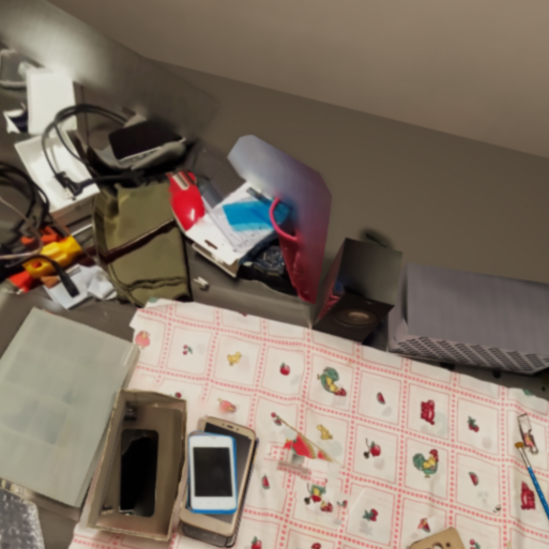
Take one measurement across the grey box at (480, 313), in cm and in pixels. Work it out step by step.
Actual size ≈ 14.8 cm
Edges: (473, 364), (486, 274)
Apparent size = √((486 - 473)² + (364 - 274)²) = 91 px
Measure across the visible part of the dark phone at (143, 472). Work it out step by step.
Actual size ≈ 5.5 cm
Edges: (119, 471), (157, 474)
Apparent size = √((157 - 119)² + (474 - 471)²) = 38 px
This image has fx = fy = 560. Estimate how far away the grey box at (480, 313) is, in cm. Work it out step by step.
Depth = focal length × actual size / apparent size = 560 × 14.8 / 91 = 91.1 cm
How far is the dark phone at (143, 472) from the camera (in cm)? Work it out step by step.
Depth = focal length × actual size / apparent size = 560 × 5.5 / 38 = 81.1 cm
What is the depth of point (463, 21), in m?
1.06
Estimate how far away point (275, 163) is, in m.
1.01
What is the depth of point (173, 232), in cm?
96.7
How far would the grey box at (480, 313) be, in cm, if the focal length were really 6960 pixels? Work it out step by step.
Depth = focal length × actual size / apparent size = 6960 × 14.8 / 91 = 1132.0 cm
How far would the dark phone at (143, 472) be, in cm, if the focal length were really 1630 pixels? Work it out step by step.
Depth = focal length × actual size / apparent size = 1630 × 5.5 / 38 = 235.9 cm
